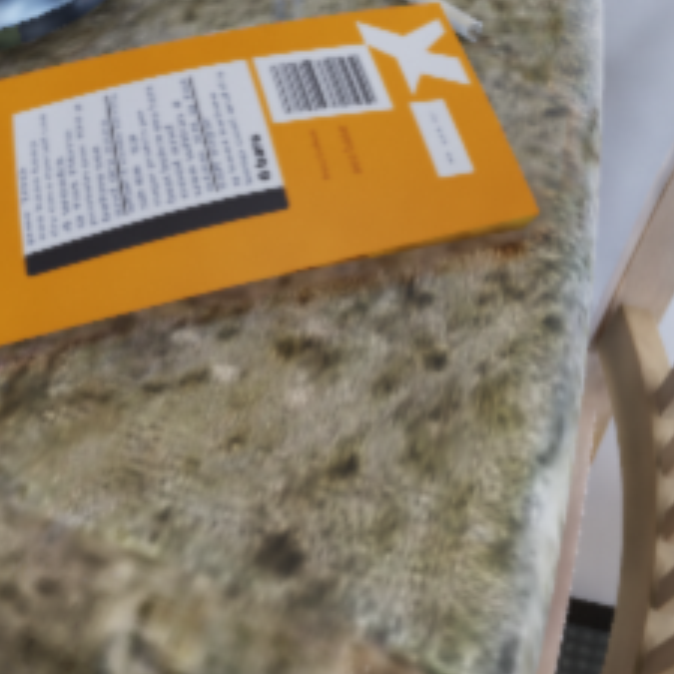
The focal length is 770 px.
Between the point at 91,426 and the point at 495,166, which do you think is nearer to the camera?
the point at 91,426

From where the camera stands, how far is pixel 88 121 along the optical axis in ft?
0.621

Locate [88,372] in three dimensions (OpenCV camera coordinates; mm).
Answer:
(-61, 9, 182)

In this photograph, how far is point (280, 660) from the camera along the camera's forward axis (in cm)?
13.7

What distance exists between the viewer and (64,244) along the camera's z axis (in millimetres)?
187

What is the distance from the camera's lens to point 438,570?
0.150 m

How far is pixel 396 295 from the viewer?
0.661 feet

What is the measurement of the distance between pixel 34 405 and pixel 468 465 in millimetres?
104

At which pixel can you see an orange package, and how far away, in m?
(220, 178), 0.193 m

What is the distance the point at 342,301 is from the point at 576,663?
103.9 centimetres

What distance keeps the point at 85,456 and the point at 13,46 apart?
21.8cm

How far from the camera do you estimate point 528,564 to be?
154 millimetres

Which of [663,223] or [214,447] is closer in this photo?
[214,447]

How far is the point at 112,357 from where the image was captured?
186 millimetres

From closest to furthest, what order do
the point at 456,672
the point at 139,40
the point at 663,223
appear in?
1. the point at 456,672
2. the point at 139,40
3. the point at 663,223

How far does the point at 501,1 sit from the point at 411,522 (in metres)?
0.271

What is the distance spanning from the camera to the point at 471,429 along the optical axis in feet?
0.568

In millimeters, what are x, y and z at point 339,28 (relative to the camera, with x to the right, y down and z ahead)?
(2, -87, 203)
